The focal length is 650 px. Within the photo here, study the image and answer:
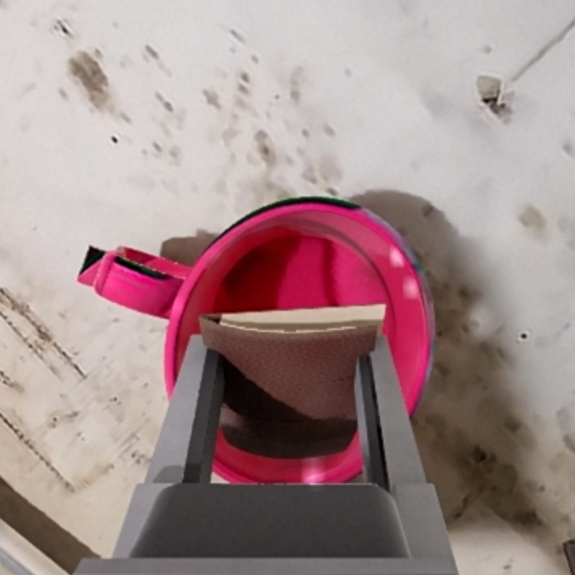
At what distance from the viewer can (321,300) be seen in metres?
0.34

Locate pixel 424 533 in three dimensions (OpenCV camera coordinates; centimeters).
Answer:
(2.1, 3.8, 10.0)

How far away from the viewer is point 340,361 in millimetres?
144

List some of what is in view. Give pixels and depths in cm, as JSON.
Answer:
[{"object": "brown sandpaper", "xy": [293, 374], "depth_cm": 14.6}]

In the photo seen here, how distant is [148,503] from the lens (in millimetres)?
106

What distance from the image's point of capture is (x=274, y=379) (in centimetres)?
14.8

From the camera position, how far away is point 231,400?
160 millimetres

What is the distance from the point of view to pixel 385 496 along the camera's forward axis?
0.202ft

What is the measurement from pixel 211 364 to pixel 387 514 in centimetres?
8.7

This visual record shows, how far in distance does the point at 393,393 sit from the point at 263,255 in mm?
209

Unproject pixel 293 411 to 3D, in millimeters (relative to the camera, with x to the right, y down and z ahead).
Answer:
(2, 31, 159)

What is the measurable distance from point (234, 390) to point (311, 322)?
27 millimetres

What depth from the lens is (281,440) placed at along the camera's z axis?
0.582ft

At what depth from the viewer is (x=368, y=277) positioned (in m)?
0.33
